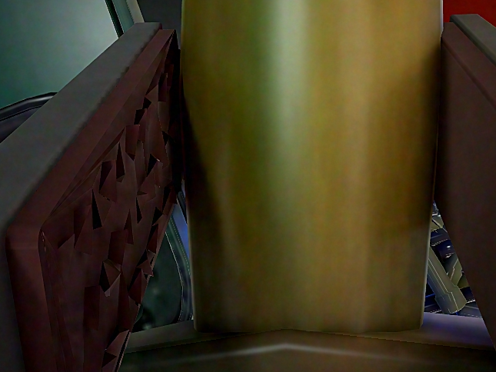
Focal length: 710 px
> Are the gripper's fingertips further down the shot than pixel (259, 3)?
yes
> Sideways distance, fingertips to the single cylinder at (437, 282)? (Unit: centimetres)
right 8.9 cm
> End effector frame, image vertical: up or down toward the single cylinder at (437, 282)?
down
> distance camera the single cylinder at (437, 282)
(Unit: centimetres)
42.5 cm
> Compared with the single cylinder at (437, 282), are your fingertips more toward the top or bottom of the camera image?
top
